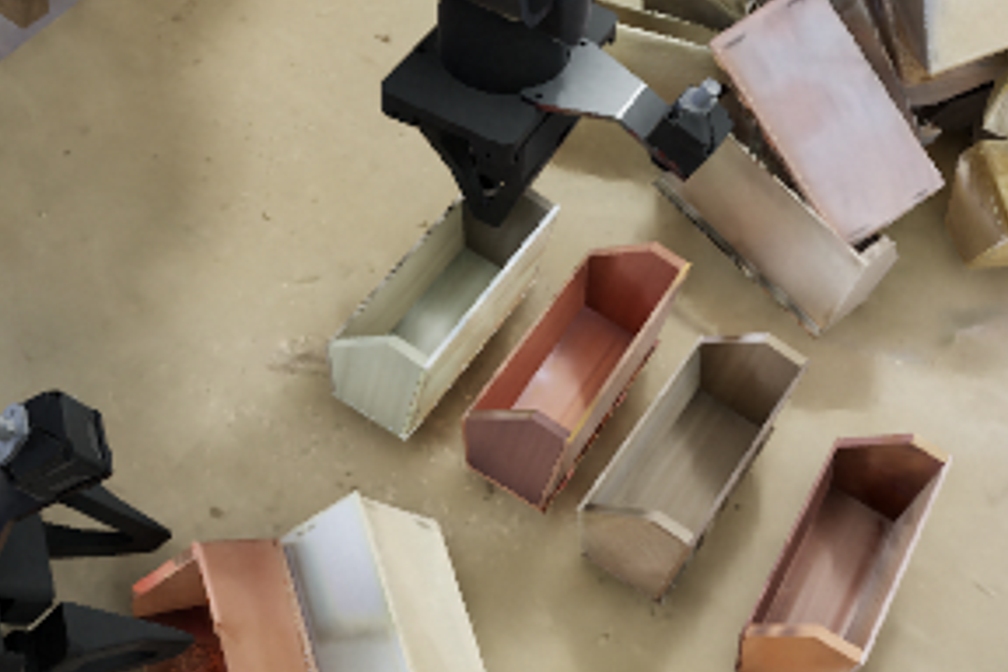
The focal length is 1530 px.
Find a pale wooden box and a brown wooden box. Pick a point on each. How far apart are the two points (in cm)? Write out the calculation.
Pale wooden box: at (390, 617), depth: about 60.0 cm
Brown wooden box: at (663, 498), depth: about 72.6 cm
Difference in the image plane: about 12.2 cm
Depth difference = 72.6 - 60.0 = 12.6 cm
Straight-line distance = sqrt(difference in the image plane^2 + depth difference^2) = sqrt(12.2^2 + 12.6^2) = 17.5 cm
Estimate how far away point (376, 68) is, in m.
0.819
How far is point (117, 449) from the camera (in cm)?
67.3
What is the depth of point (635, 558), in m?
0.681
